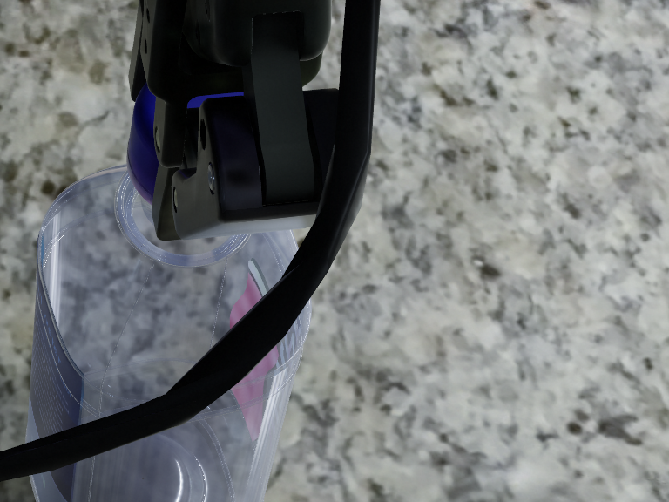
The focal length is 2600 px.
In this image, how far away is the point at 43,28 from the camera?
0.819 m

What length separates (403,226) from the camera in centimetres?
79.9

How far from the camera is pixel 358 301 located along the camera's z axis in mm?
783

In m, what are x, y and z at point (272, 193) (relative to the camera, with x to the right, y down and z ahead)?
(-0.011, -0.011, 0.476)

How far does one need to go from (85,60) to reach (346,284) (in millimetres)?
111

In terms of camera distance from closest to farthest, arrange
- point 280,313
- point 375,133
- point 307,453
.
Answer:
point 280,313, point 307,453, point 375,133

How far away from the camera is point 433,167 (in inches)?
31.93

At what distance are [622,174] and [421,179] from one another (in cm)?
6.5

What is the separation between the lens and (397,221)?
0.799 metres

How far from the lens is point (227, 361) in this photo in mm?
394

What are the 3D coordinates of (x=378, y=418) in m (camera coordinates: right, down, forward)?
(0.013, 0.049, 0.764)

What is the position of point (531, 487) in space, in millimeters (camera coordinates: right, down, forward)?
(58, 69, 759)

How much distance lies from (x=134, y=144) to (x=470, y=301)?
0.233m

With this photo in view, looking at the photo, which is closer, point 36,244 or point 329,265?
point 329,265

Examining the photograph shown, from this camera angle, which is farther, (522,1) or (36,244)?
(522,1)

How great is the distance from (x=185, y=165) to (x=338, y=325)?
239 mm

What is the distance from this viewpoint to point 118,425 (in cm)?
39.3

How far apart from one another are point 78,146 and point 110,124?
0.013m

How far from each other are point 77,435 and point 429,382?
38.5 cm

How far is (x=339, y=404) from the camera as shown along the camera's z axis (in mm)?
765

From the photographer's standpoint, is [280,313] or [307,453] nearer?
[280,313]

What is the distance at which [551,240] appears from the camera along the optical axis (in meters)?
0.803

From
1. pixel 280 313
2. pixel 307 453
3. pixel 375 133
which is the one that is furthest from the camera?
pixel 375 133
